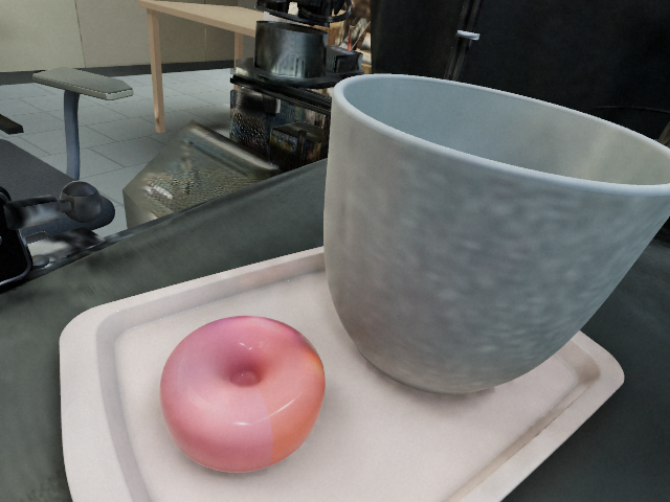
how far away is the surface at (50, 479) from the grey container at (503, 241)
15.6 centimetres
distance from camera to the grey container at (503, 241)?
11.5 centimetres
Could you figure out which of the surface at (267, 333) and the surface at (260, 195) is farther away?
the surface at (260, 195)
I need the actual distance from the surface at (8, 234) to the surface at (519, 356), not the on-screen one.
21.8 centimetres
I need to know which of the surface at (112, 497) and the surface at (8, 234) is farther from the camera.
the surface at (8, 234)
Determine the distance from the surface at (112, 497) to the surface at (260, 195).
23.2 centimetres
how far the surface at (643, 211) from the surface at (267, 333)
12.6 centimetres
